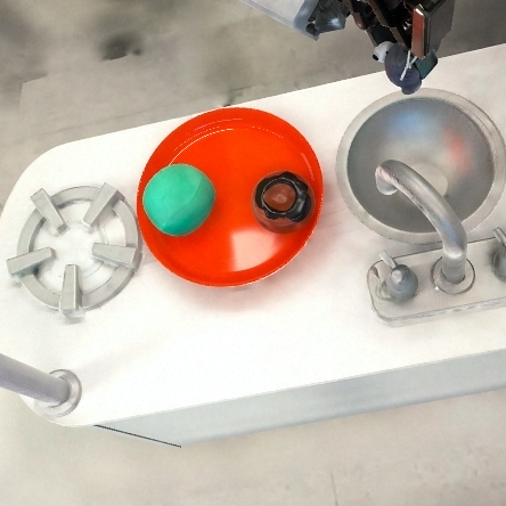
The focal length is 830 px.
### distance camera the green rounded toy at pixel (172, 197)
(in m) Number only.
0.760

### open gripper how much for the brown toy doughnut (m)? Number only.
0.058

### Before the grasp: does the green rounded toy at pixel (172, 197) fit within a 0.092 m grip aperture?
Yes

